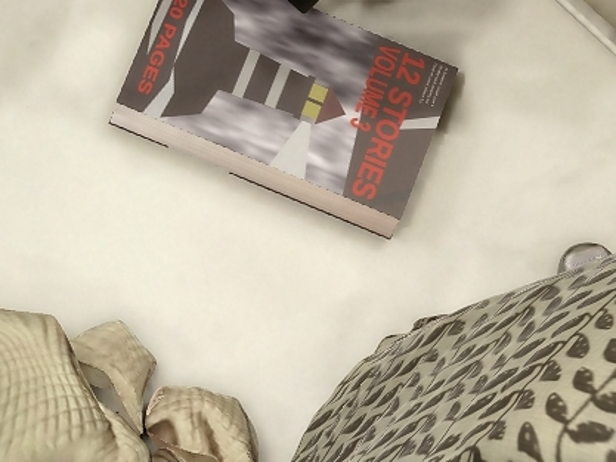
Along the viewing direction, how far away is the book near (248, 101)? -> 2.35 m
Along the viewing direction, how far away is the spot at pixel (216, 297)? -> 2.34 m
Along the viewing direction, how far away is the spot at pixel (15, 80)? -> 2.37 m
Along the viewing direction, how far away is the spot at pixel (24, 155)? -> 2.35 m
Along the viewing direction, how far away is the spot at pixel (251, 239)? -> 2.35 m
